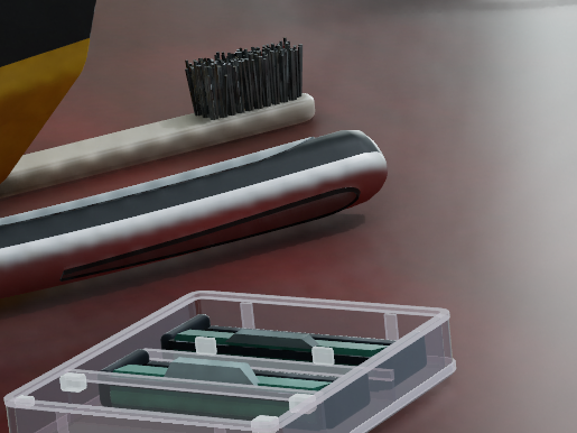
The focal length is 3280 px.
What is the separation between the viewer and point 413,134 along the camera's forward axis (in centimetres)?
60.2

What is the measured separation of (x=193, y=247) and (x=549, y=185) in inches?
2.60

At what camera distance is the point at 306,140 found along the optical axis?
541 mm

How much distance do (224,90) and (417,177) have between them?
0.053 m

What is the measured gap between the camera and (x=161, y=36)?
70.6 cm

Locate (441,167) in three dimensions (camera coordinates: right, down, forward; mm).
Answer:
(27, -9, 576)

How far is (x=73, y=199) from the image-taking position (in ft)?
1.905

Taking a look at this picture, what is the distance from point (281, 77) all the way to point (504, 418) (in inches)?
7.19

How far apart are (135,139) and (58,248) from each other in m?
0.088

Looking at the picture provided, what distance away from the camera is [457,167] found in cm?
57.5

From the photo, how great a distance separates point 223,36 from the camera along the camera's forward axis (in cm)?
70.0

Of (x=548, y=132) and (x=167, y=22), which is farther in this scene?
(x=167, y=22)

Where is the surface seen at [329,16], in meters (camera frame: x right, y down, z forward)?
(0.009, -0.043, 0.710)

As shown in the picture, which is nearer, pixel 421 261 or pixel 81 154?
pixel 421 261

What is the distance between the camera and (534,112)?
0.608 m

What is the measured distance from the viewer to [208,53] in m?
0.685
